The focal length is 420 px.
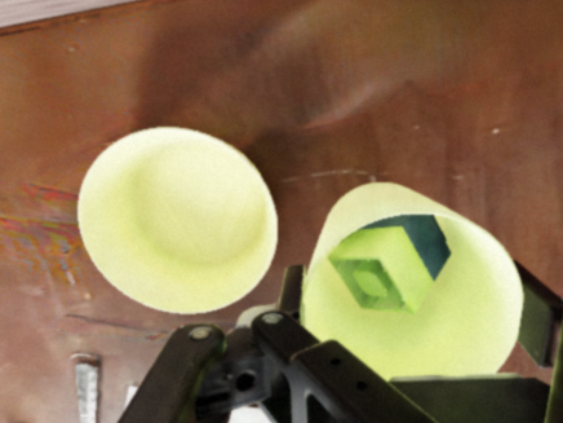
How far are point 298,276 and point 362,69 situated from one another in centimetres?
17.4

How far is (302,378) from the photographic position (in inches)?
3.60

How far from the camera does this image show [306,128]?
0.934 feet

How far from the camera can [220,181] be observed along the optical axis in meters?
0.299

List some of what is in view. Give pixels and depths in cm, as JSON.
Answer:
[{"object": "silver utensil", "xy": [85, 392], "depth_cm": 36.8}, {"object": "yellow bowl", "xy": [190, 199], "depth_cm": 30.5}]

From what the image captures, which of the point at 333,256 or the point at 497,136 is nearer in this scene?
the point at 333,256

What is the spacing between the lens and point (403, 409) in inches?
2.94

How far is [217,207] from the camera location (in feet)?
1.002

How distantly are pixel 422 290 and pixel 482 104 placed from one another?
16.0 cm

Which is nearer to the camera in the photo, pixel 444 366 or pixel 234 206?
pixel 444 366

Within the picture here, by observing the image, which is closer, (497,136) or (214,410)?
(214,410)

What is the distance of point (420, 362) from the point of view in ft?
0.547

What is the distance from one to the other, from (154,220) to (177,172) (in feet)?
0.133

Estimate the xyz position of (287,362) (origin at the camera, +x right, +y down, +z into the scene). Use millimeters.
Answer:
(2, 35, 98)

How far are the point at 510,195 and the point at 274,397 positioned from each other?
24.3 centimetres

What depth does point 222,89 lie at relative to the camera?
28.2cm

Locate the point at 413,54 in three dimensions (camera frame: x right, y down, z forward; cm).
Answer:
(8.6, -10.1, 26.2)

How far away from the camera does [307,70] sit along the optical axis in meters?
0.273
